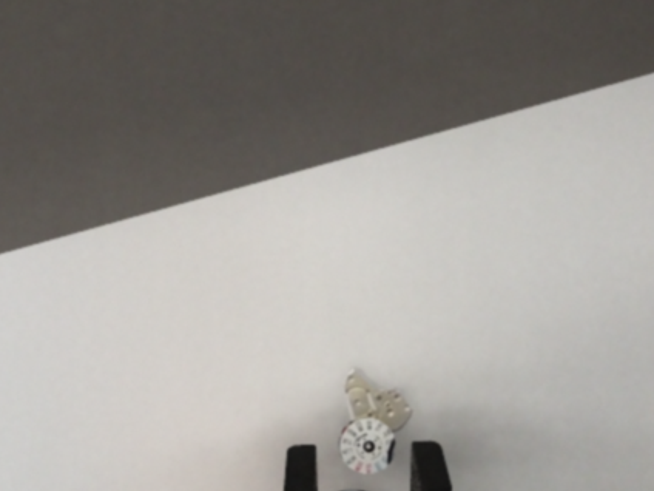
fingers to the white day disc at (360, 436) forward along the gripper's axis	2 cm
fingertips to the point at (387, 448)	2 cm
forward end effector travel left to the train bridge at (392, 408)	2 cm
